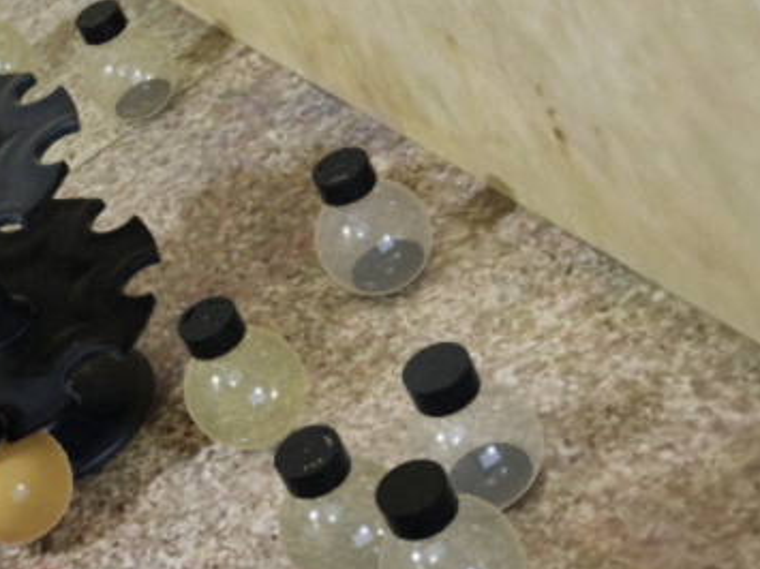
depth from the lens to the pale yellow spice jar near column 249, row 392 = 1.2 m
